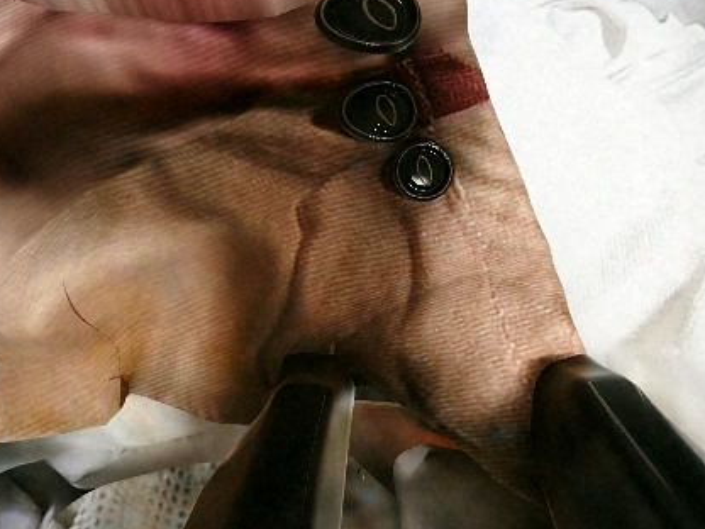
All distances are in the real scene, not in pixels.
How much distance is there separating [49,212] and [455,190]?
0.217 feet

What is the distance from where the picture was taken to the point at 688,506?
0.051 metres

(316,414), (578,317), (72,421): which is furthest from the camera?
(578,317)

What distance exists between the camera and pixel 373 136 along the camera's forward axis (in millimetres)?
76

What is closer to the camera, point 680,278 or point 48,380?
point 48,380

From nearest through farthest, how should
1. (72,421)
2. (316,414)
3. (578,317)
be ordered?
(316,414)
(72,421)
(578,317)

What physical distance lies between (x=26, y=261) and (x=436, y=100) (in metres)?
0.070

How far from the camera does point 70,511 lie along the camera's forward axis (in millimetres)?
116

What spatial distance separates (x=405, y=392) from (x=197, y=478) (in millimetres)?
54

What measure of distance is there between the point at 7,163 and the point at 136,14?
1.21 inches

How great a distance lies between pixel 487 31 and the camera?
0.536ft

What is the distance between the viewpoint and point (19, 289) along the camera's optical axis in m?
0.072

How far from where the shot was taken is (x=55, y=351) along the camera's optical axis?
0.083m

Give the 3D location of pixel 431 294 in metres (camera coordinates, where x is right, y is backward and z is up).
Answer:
(0.014, -0.088, -0.005)

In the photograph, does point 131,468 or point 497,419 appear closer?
point 497,419

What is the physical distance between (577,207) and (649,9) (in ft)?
0.243

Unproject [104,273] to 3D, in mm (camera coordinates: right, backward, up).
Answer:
(-43, -82, -2)

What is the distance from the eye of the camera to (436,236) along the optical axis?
84 mm

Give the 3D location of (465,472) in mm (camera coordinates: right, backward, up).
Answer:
(24, -104, -45)

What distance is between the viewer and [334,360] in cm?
9.2

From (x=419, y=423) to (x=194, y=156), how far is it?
0.246 ft

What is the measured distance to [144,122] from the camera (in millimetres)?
79
